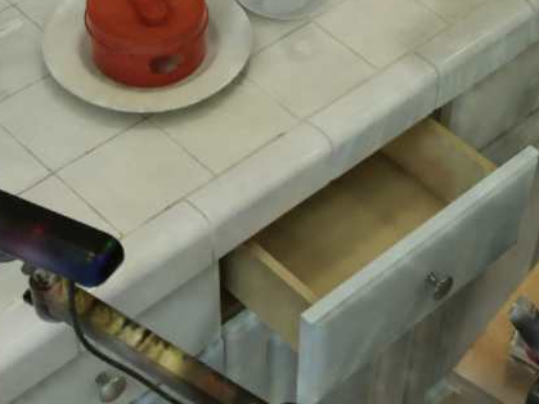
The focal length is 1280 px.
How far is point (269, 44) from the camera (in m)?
1.346
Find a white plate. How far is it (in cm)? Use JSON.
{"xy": [214, 73], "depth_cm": 128.0}
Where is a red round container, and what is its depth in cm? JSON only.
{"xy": [169, 16], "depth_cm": 125.8}
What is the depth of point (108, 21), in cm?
124.6
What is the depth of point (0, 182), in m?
1.197
